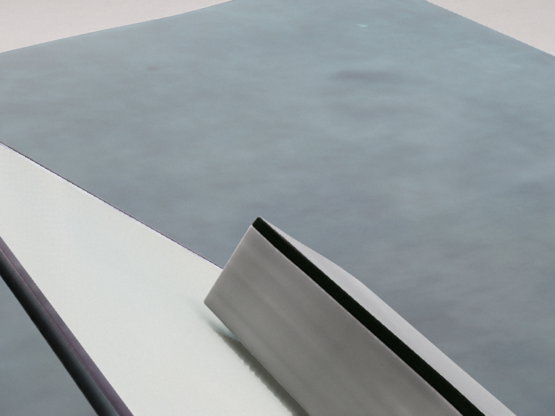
Report the point-to-point distance between the rectangular block at 268,292 and pixel 146,240. I need it in cm.
8.2

Estimate depth: pixel 331,373. I need it in cm.
29.7

whats closer to the camera pixel 146,240 or the rectangular block at 268,292
rectangular block at 268,292

How far away from the viewer does pixel 14,292 sit (cm)?
25.1

Calculate the distance from pixel 299,286 to pixel 238,293. I need it in cm.
2.2

How much distance separates the camera from pixel 60,334 (cm)?
23.4

What is the depth value of pixel 130,296 (cm)?
30.5

If I drew a straight line from pixel 60,334 to pixel 14,292, how long would it be (cm)?
2.2

